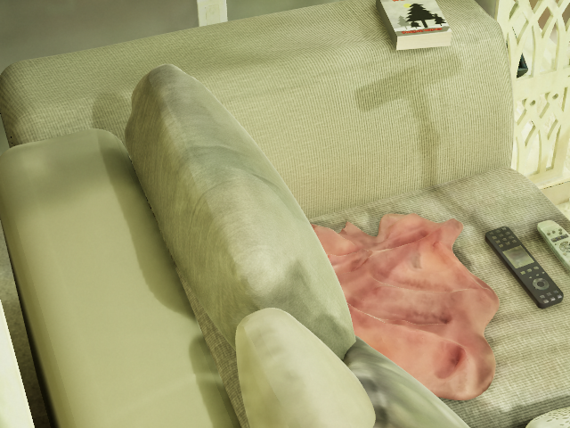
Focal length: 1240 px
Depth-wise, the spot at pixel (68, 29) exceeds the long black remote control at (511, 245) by 0.48 m.
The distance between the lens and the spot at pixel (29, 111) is 2.16 m.
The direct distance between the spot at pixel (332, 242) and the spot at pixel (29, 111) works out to 0.60 m.
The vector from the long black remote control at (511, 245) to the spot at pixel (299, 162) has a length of 0.43 m.
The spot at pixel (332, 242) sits 2.31 m from the camera.
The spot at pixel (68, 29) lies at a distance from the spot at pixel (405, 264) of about 1.02 m.
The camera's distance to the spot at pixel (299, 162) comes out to 2.31 m.
